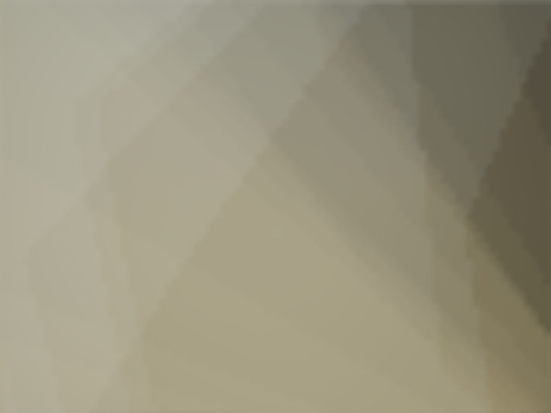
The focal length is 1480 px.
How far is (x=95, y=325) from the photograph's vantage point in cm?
276.8

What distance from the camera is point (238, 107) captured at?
2.795 metres

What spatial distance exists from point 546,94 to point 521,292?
1.501 feet

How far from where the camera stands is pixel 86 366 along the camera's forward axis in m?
2.784

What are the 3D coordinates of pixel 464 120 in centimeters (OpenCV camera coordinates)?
(39.6, -18.1, 309.6)

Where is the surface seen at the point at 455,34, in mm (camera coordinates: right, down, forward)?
(369, -351, 3019)

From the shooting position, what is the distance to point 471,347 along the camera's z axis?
3298mm

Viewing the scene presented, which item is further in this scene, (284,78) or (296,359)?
(296,359)

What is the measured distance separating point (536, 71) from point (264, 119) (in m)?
0.678

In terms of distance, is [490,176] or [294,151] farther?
[490,176]

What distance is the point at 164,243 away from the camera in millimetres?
2795

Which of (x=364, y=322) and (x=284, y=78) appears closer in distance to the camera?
(x=284, y=78)

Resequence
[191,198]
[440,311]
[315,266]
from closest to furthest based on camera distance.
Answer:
1. [191,198]
2. [315,266]
3. [440,311]

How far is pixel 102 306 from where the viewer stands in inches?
108.84

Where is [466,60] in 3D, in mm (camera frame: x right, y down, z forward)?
(394, -302, 3053)

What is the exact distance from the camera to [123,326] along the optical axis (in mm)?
2801

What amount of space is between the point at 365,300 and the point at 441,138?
373 millimetres

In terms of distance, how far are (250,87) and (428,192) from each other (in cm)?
51.8

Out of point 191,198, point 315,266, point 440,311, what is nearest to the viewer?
point 191,198

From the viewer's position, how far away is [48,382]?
2.750 meters

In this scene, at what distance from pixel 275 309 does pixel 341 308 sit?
0.165 meters

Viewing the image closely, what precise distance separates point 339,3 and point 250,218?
451 millimetres

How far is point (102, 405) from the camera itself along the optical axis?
9.280ft
